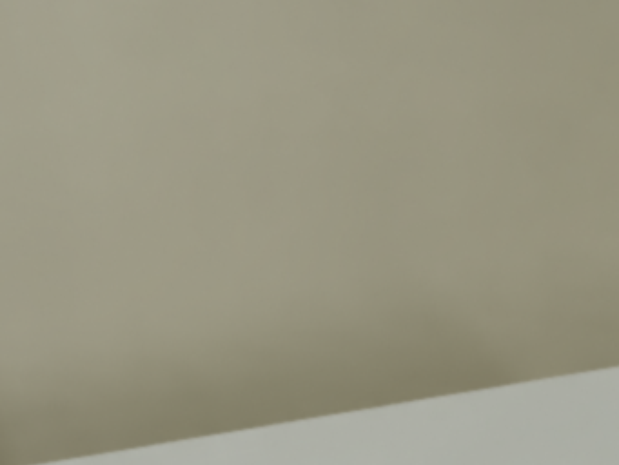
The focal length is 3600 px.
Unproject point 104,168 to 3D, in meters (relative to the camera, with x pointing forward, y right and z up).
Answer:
(1.302, -0.074, 0.023)

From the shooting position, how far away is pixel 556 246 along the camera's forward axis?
55.43 inches

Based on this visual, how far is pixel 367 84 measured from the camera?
1340 mm

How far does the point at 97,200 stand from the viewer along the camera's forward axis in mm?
1306

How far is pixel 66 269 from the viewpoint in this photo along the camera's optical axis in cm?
131.1

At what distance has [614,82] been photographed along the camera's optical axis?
139.1 cm

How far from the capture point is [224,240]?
1.337m

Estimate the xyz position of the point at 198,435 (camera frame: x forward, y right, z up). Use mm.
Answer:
(1365, -42, -77)

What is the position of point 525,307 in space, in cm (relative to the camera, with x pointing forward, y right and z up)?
(141.2, 8.5, -2.9)

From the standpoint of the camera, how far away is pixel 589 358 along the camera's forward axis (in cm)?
143.6

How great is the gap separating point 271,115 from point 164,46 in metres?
0.055

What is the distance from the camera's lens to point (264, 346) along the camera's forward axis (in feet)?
4.472

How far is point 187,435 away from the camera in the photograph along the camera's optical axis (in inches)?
53.65
